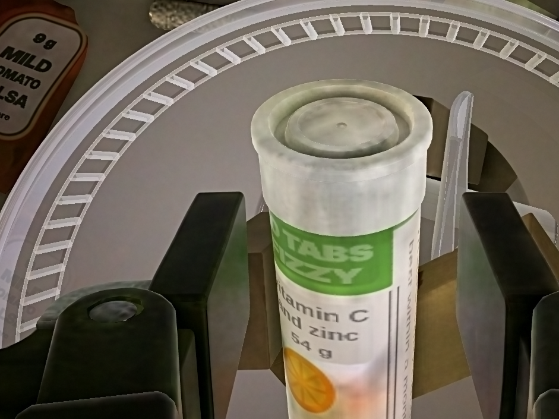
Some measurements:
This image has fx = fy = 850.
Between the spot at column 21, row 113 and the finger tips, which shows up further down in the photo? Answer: the finger tips
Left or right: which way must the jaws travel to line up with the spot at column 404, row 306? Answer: right
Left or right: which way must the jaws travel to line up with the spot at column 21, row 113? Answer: left
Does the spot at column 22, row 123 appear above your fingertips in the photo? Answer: yes
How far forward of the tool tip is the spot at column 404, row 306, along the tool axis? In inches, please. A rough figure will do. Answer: about 1 in
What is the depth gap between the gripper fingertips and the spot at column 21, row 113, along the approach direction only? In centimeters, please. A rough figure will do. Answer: about 14 cm
